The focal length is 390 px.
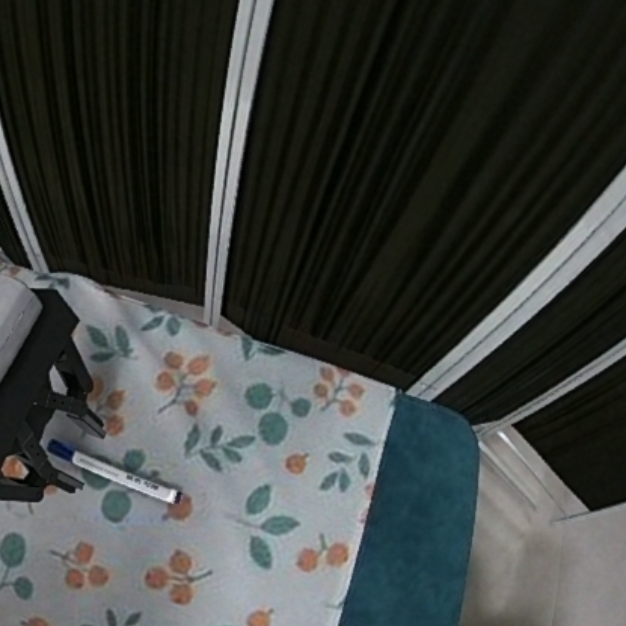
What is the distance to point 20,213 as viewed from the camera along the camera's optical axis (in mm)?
740

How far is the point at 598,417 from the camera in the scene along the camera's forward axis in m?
0.821

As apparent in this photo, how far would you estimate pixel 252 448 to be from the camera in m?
0.374

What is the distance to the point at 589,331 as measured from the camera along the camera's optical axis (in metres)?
0.602

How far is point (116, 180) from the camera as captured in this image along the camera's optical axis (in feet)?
2.262

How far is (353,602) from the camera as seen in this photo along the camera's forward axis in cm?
30.5

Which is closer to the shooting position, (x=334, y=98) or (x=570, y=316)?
(x=334, y=98)

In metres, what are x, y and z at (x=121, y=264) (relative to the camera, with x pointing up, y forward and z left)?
(0.137, 0.899, 0.482)

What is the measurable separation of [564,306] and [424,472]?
0.329m

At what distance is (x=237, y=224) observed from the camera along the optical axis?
2.458 feet

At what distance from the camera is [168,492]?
0.311 meters

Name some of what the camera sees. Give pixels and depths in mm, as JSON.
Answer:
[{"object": "white marker pen", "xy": [121, 475], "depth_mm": 306}]

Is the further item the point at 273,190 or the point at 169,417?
the point at 273,190

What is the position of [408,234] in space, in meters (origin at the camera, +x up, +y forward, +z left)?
(0.119, 0.560, -0.141)

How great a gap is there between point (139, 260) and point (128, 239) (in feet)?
0.229

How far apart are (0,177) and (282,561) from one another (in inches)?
37.16

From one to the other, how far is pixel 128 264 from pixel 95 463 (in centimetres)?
69.7

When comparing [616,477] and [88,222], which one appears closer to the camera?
[88,222]
